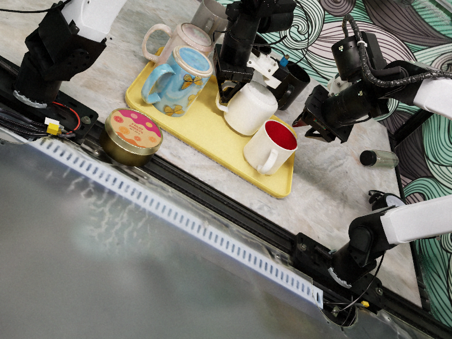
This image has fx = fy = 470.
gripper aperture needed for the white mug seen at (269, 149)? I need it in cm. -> 8.0
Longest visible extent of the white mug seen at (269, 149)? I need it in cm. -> 11.4
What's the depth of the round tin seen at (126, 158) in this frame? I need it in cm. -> 74.8
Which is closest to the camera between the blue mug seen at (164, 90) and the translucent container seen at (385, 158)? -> blue mug
